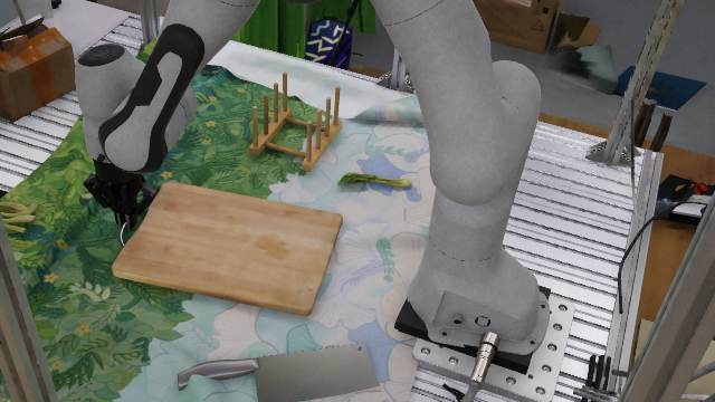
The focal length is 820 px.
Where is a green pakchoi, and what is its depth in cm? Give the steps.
Location: (351, 178)
Endpoints: (342, 178), (412, 181)
Size in the image = √((412 − 342)² + (181 − 178)²) = 70 px
Physical size ≈ 13.5 cm
Distance = focal length × physical size ÷ size in the image = 820 × 13.5 ÷ 70 = 158.1 cm
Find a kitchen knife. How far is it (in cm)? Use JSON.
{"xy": [276, 382], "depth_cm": 121.2}
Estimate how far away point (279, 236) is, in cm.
142.8
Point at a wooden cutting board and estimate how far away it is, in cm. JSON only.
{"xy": [265, 236], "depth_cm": 142.6}
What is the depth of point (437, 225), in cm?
116.9
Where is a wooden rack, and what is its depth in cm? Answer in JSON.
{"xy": [330, 130], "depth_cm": 167.2}
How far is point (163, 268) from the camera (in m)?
1.352
